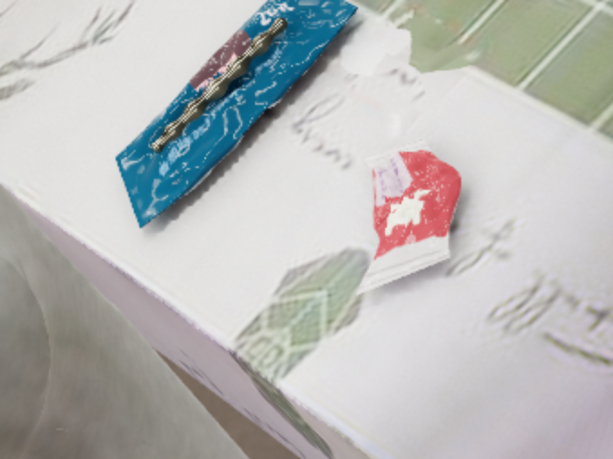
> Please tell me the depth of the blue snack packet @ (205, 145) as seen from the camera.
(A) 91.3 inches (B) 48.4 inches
B
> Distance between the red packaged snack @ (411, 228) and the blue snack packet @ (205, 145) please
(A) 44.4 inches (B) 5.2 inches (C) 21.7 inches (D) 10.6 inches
B
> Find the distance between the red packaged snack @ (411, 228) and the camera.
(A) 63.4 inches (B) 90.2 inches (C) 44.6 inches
C
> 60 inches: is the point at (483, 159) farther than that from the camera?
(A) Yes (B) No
B
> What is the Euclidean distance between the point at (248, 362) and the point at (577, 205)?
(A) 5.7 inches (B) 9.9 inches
A
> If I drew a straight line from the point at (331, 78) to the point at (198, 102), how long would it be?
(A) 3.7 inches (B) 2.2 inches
B
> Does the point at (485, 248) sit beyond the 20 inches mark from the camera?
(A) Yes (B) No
A
